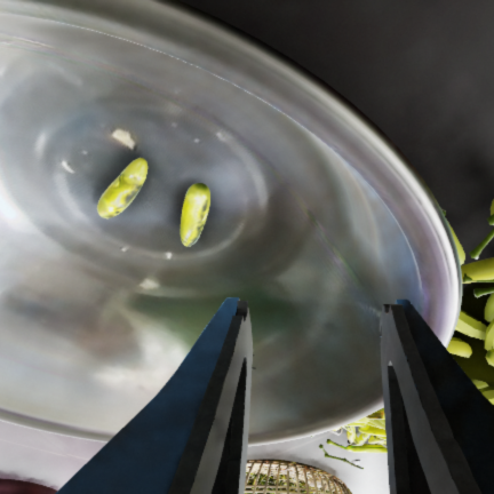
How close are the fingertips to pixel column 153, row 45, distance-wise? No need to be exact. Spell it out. seven centimetres
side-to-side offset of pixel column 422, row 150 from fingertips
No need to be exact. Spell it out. five centimetres right
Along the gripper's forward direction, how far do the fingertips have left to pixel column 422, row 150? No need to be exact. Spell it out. twelve centimetres
